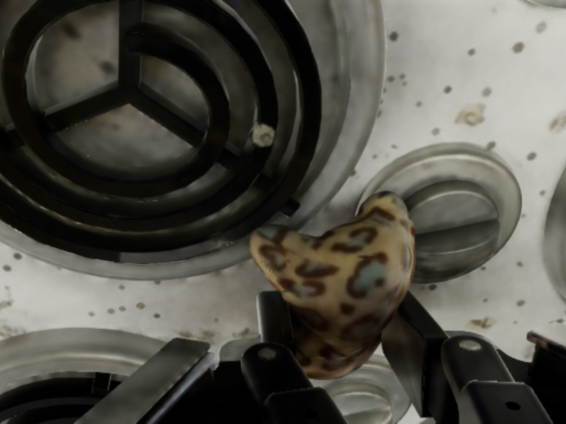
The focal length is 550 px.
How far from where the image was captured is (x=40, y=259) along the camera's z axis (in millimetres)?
166

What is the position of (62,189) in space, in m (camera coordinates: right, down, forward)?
(-0.061, -0.006, 0.150)

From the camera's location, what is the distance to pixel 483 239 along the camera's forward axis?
6.56 inches

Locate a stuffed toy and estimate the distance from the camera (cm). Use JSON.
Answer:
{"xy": [374, 256], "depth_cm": 14.7}

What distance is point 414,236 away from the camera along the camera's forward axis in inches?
6.53

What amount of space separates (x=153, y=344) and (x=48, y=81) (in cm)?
10.5

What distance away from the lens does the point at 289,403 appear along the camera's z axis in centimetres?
9.7

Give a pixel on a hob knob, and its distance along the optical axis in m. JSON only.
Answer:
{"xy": [464, 213], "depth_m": 0.170}

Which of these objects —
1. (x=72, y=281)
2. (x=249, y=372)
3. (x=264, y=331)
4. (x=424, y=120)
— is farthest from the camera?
(x=72, y=281)

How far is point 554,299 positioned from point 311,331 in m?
0.108

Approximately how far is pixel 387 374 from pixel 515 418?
0.429 feet

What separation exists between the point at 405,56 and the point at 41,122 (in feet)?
0.321

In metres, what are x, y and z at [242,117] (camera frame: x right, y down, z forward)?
(-0.011, -0.026, 0.151)

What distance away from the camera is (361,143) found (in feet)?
0.504

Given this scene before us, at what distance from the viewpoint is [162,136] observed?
5.99 inches

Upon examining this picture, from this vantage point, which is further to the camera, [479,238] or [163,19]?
[479,238]

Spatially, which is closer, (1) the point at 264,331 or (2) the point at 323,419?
(2) the point at 323,419

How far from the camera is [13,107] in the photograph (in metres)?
0.130

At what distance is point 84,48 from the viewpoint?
0.136 metres
